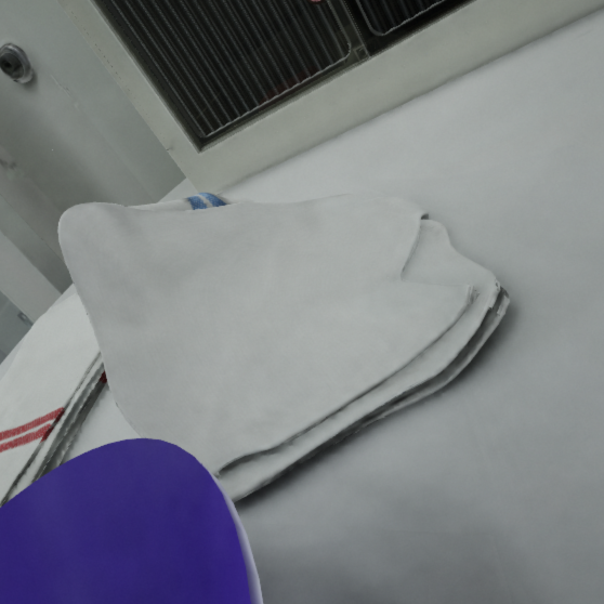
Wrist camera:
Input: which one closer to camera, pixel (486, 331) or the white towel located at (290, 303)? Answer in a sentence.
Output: Of pixel (486, 331) and the white towel located at (290, 303), the shallower in depth is pixel (486, 331).
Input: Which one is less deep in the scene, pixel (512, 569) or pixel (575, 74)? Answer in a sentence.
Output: Checking pixel (512, 569) against pixel (575, 74), the one with less depth is pixel (512, 569).
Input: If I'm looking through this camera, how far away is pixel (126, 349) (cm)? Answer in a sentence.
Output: Relative to the camera, pixel (126, 349) sits at a depth of 23.3cm.
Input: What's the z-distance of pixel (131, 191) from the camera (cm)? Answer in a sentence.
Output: From the viewpoint of this photo, pixel (131, 191) is 105.9cm away.
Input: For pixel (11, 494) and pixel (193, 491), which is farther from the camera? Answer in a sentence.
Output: Between pixel (11, 494) and pixel (193, 491), the one lying at greater depth is pixel (11, 494).
